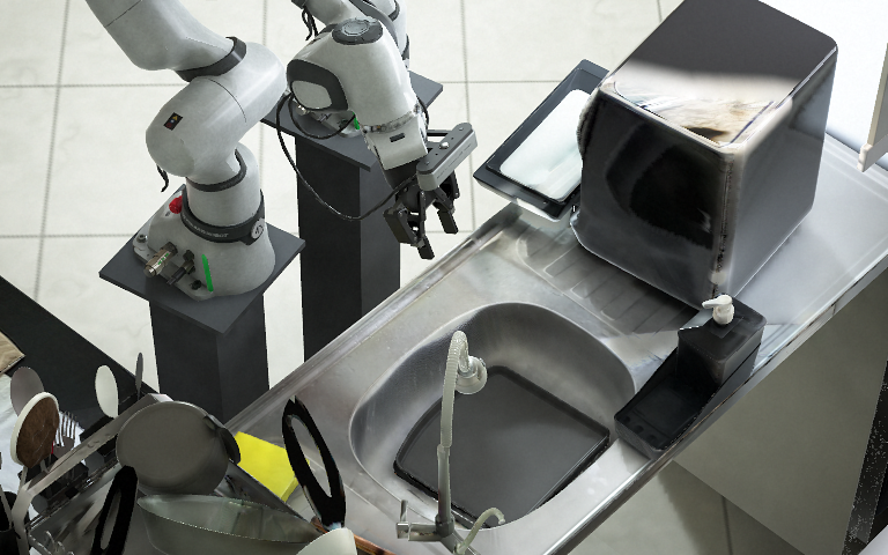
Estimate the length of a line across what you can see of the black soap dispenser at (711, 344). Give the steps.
Real size ~ 15.4 cm
Edges: (679, 380), (747, 305)
Size in pixels = sqrt((747 - 679)**2 + (380 - 305)**2) = 101 px
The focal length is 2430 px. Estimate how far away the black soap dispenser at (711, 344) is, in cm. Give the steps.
Distance from the camera = focal length * real size / size in pixels = 2430 * 15.4 / 101 = 370.5 cm
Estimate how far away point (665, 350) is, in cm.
371.5
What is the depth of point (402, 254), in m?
5.05
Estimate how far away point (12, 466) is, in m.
3.71
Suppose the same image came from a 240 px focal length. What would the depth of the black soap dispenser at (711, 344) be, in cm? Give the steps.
Distance from the camera = focal length * real size / size in pixels = 240 * 15.4 / 101 = 36.6 cm
